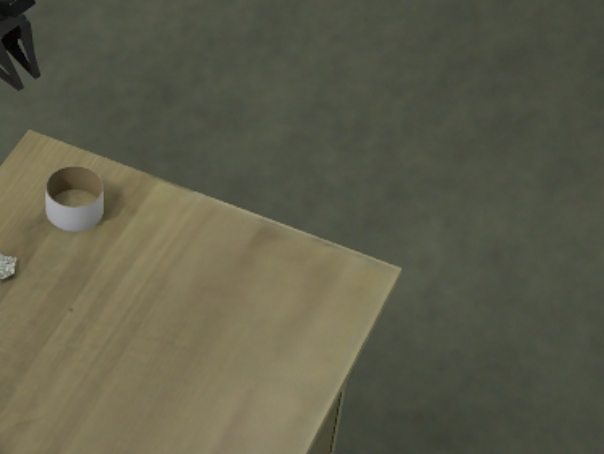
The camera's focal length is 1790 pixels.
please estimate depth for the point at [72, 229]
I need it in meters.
~2.48m

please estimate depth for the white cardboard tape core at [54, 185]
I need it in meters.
~2.50m

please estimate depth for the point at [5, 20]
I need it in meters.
~2.45m

